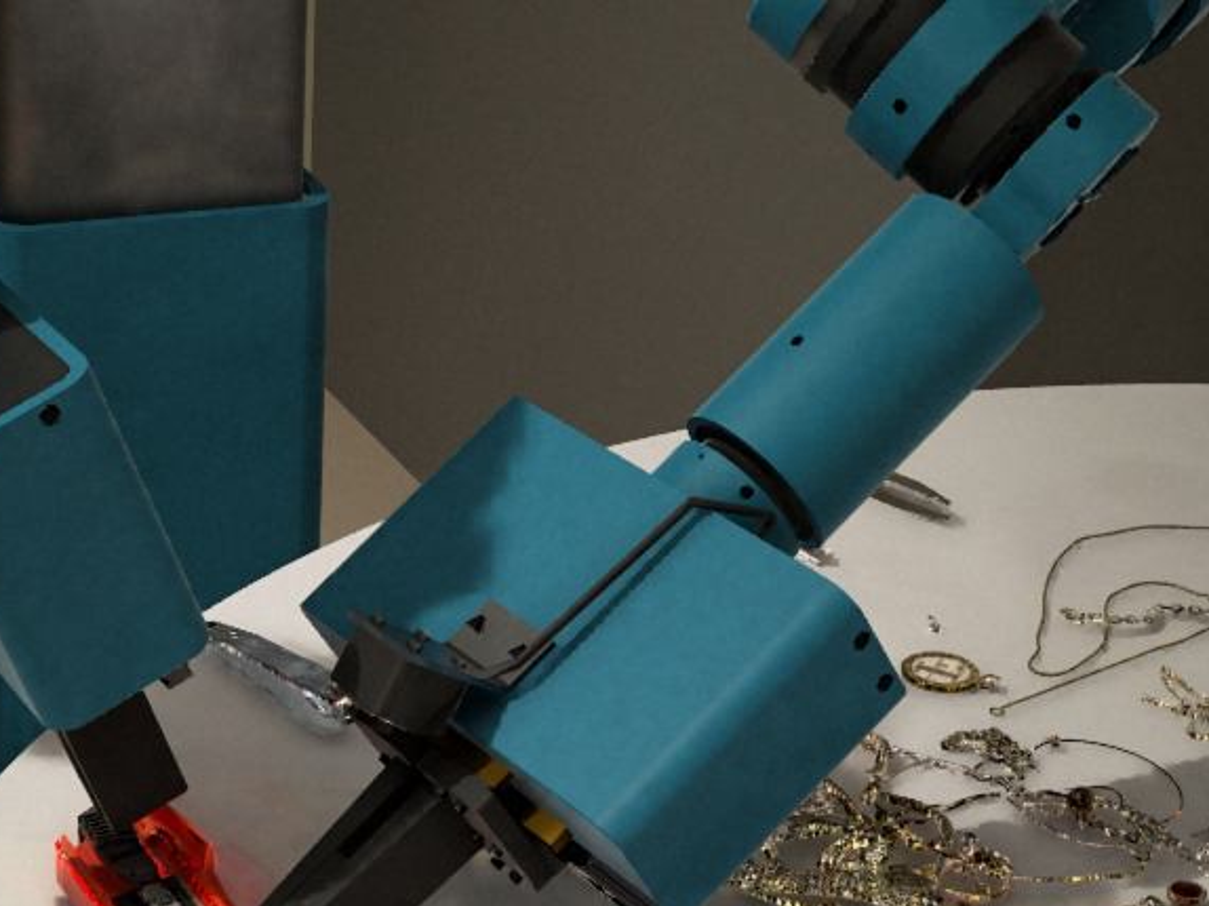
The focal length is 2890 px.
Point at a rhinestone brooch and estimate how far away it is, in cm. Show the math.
Location: (845, 848)
Opposite edges: (821, 856), (892, 849)
Size in pixels = √((892 - 821)² + (856 - 849)²) = 71 px
Physical size ≈ 2.0 cm
Depth = focal length × physical size / size in pixels = 2890 × 2.0 / 71 = 81.4 cm
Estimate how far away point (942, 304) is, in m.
0.745
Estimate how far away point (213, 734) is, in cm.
88.7
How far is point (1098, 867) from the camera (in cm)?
84.1
